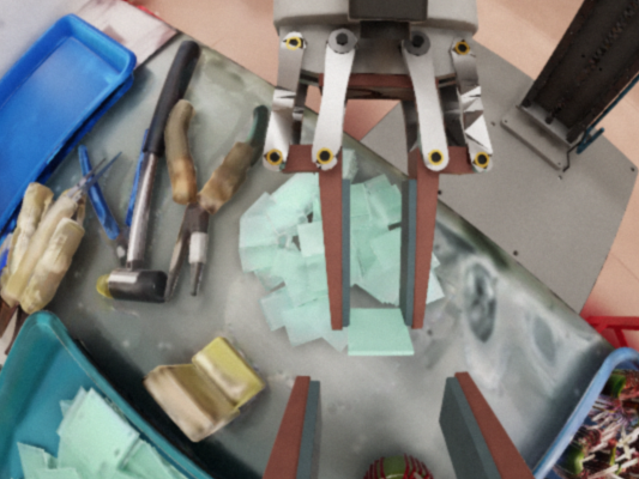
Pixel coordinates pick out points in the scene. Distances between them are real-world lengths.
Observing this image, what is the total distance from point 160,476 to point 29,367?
0.459 ft

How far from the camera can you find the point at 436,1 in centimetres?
11.1

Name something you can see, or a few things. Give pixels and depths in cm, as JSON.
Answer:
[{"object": "green spacer", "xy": [369, 333], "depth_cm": 13.5}, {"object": "brown handled pliers", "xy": [240, 152], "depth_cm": 25.5}, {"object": "black handled mallet", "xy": [181, 70], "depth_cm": 29.0}]

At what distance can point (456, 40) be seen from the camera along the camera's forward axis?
0.383ft

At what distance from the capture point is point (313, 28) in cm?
12.5

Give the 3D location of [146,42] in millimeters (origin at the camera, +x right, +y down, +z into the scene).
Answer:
(-202, -224, 337)

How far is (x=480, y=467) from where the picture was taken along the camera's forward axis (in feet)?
0.213

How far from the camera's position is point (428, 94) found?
121 millimetres

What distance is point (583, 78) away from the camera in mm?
463

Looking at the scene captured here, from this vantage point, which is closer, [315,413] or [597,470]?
[315,413]

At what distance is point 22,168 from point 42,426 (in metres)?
0.272

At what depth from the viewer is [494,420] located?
0.076 m

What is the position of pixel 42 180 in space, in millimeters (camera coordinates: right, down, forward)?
(-282, -59, 286)

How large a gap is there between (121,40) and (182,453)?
1.427 feet

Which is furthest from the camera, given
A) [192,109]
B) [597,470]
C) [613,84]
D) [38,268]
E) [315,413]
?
[613,84]

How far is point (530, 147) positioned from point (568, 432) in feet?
2.111

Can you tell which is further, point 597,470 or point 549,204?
point 549,204

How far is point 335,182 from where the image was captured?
0.133m
